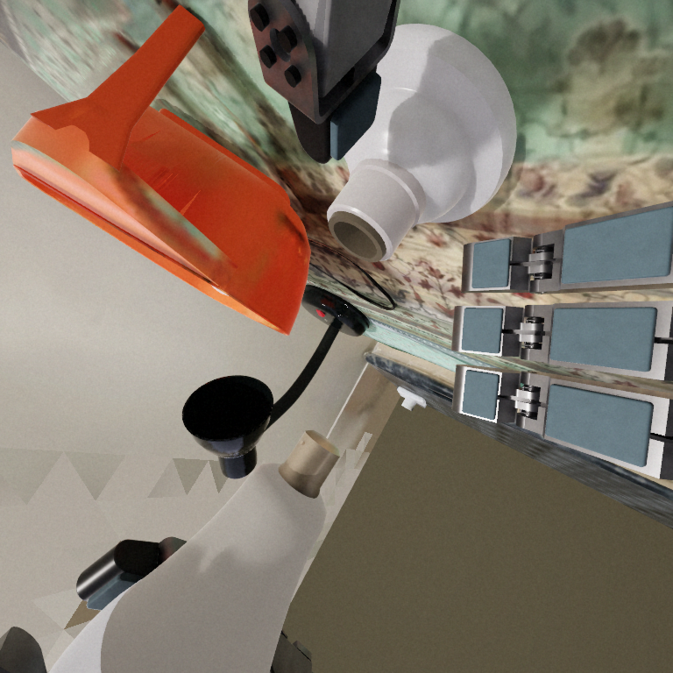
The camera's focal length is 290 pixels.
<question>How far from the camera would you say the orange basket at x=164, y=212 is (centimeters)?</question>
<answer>17.4 cm.</answer>
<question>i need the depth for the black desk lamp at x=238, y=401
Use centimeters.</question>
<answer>51.0 cm.</answer>
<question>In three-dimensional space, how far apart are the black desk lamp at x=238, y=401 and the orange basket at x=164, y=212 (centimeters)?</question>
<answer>39.2 cm.</answer>
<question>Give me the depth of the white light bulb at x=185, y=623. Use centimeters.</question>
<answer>10.2 cm.</answer>
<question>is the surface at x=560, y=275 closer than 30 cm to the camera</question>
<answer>Yes.</answer>
